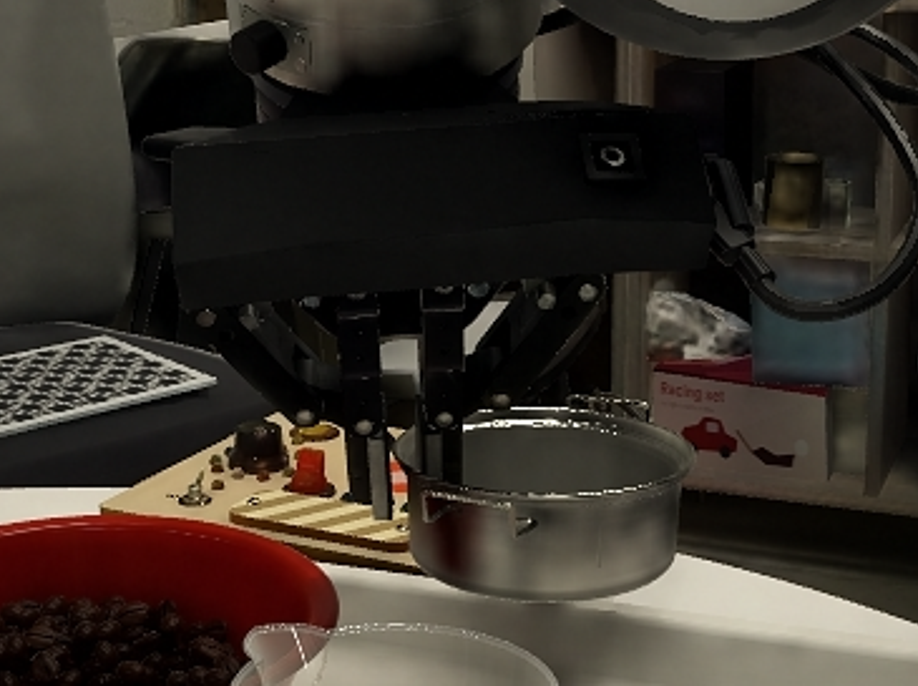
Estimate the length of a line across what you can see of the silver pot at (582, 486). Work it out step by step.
Physical span ≈ 8.9 cm
Edge pixels: (407, 526), (681, 481)
Span in the image = √((681 - 407)² + (526 - 481)²) = 278 px
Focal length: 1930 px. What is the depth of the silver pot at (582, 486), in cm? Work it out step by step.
Depth = focal length × physical span / span in the image = 1930 × 8.9 / 278 = 61.8 cm
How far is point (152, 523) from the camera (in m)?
0.679
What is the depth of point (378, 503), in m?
0.623
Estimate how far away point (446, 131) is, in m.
0.478
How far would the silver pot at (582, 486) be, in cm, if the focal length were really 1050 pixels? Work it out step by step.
Depth = focal length × physical span / span in the image = 1050 × 8.9 / 278 = 33.6 cm
